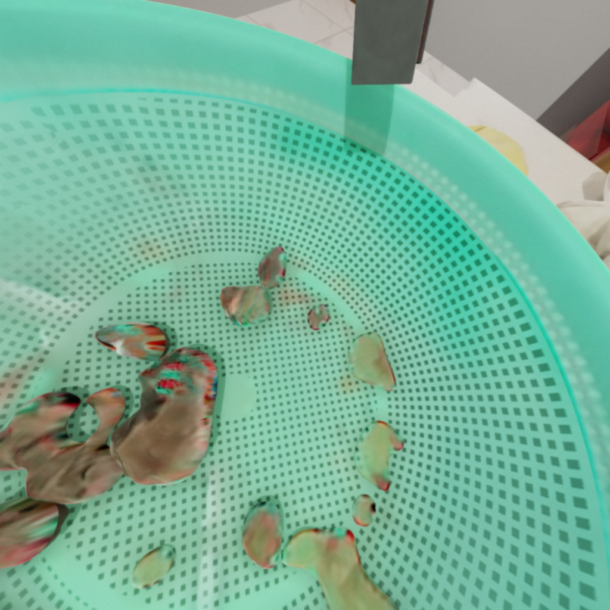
Could you estimate how far the brown scrap at pixel [152, 445] is from the camera in cm? Digits only. -> 11.0
Checking: how far is the food scrap at pixel [137, 333] from my camera right now in cm? Digits only. -> 12.7
Could you estimate how far point [31, 440] is from the camera in cm? Digits only. -> 10.7
Point [176, 487] is how far from the camera in cm? Digits only. -> 12.5
Report the depth value at point [134, 584]. I need it in cm. Digits only. -> 10.6
